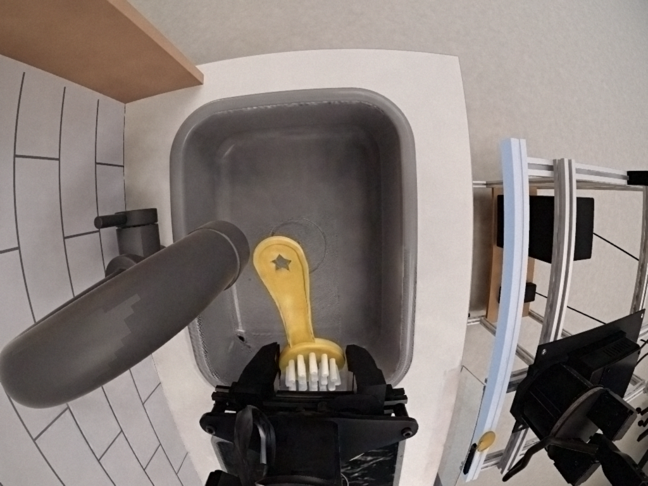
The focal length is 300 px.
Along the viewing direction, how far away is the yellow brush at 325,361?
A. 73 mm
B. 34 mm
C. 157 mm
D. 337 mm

C

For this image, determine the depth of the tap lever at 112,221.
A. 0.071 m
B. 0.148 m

B

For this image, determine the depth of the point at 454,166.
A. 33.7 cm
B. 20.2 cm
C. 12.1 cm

B

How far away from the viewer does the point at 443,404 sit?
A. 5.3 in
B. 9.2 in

B

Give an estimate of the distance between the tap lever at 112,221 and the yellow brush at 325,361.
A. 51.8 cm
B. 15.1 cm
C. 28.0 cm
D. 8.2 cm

B

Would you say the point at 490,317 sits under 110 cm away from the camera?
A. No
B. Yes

B

